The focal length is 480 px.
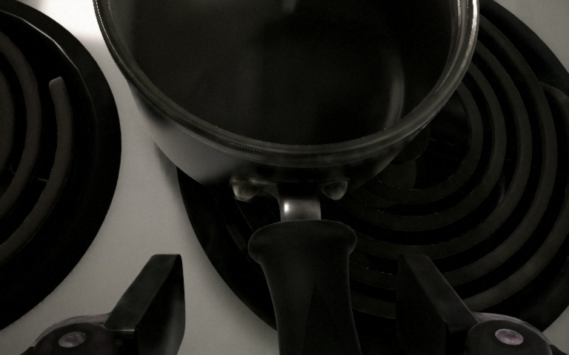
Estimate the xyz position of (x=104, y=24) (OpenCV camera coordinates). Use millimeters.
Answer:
(-63, -54, 166)

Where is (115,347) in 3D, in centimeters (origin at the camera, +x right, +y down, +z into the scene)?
(-2.6, 2.6, 7.3)

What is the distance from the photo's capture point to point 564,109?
0.865ft

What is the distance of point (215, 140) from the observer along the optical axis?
159mm

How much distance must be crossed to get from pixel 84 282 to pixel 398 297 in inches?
6.16

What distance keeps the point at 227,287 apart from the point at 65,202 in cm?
9.3

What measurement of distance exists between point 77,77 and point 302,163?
0.145m

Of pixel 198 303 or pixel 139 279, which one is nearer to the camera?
pixel 139 279

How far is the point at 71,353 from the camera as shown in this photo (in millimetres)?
70

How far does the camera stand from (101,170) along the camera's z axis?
0.231 meters

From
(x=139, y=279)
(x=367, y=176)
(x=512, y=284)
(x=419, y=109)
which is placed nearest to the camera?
(x=139, y=279)

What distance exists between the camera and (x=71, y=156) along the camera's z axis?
0.223m

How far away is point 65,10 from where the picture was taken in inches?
10.21

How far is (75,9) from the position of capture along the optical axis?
0.260 m

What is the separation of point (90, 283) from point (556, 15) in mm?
313

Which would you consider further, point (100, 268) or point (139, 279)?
point (100, 268)

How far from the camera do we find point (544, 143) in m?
0.256

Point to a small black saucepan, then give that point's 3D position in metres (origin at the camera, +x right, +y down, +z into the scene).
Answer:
[301,259], at (0.005, 0.025, 0.148)
